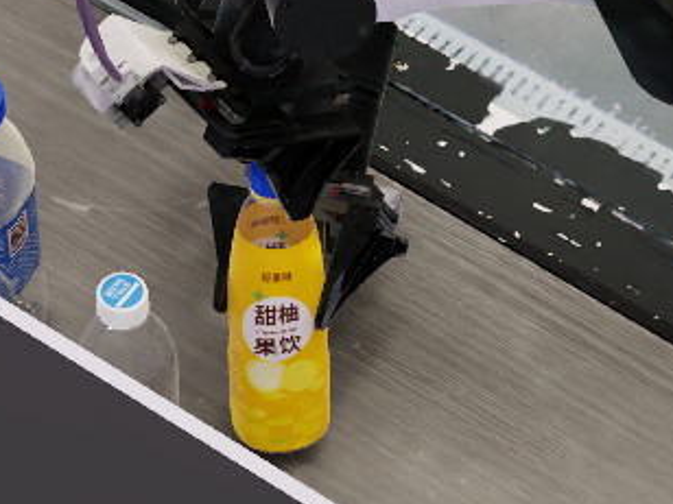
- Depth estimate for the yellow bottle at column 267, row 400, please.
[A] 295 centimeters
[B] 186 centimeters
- [B]
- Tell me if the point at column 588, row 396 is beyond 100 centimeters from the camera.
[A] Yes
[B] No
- [A]
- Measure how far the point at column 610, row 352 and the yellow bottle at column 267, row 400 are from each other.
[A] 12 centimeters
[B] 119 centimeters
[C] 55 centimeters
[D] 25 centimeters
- [D]
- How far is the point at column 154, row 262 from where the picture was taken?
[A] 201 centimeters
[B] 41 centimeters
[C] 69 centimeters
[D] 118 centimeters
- [A]
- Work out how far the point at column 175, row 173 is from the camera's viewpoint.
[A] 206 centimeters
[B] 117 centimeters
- [A]
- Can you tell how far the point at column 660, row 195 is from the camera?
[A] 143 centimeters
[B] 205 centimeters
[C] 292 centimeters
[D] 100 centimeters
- [B]
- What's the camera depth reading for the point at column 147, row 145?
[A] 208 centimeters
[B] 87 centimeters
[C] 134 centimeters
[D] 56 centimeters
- [A]
